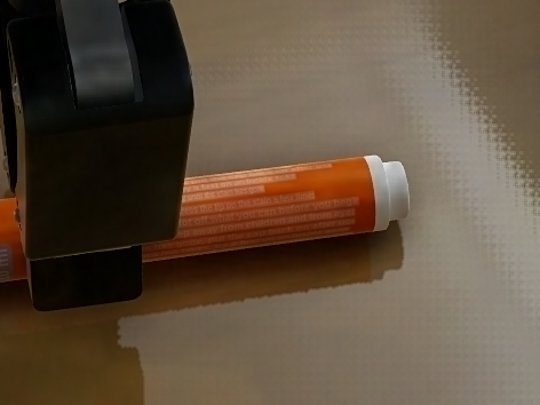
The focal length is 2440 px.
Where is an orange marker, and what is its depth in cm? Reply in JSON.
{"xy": [316, 193], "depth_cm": 49.6}
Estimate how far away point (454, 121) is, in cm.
53.0
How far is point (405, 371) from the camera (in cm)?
48.5
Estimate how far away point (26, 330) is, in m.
0.492
